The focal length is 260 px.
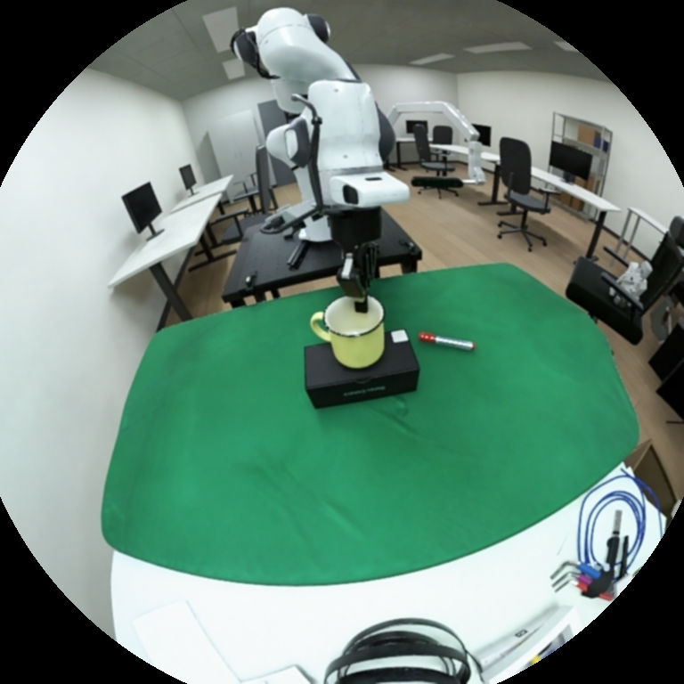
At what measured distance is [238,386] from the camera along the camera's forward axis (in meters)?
0.552

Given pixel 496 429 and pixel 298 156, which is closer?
pixel 298 156

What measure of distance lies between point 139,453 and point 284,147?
0.892 metres

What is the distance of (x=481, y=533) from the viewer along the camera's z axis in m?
0.284

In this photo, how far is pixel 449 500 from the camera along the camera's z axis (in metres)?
0.335

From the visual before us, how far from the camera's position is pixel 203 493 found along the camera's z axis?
38.6cm

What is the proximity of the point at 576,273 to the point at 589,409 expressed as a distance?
118.3 cm

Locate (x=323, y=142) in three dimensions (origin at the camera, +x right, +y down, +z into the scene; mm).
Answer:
(-22, -236, 244)

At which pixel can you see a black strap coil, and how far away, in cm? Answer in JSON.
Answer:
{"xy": [411, 622], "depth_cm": 20.5}

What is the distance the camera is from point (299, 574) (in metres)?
0.281

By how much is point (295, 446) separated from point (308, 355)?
6.76 inches

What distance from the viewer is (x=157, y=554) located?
0.287 metres

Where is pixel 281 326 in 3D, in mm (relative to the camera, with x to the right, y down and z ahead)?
(-157, -41, 664)

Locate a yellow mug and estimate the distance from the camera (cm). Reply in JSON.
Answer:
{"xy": [356, 342], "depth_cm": 37.2}

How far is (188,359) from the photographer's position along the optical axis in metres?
0.636

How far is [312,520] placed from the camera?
13.60 inches

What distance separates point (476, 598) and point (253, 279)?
93.4cm

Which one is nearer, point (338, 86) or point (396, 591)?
point (338, 86)

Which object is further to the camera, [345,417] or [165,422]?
[165,422]
